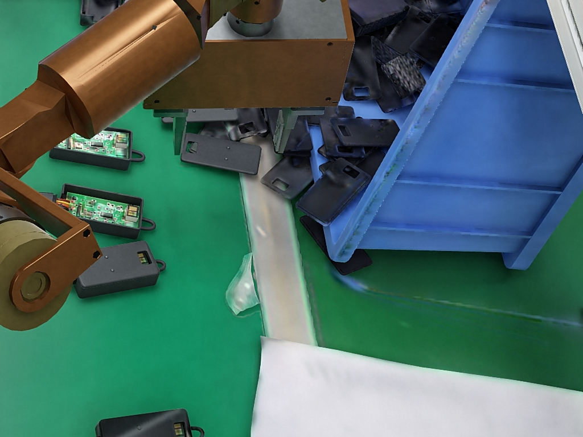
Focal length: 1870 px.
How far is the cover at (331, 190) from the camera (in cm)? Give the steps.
Actual size ≈ 3.6 cm
Edge pixels: (318, 178), (347, 205)
Size in the image = sqrt((347 - 318)^2 + (205 - 178)^2) = 40 px
Distance = focal length * actual size / size in the image = 1870 * 3.6 / 40 = 168.3 cm
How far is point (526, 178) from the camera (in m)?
1.532
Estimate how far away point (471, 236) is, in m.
1.583
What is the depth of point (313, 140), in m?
1.634
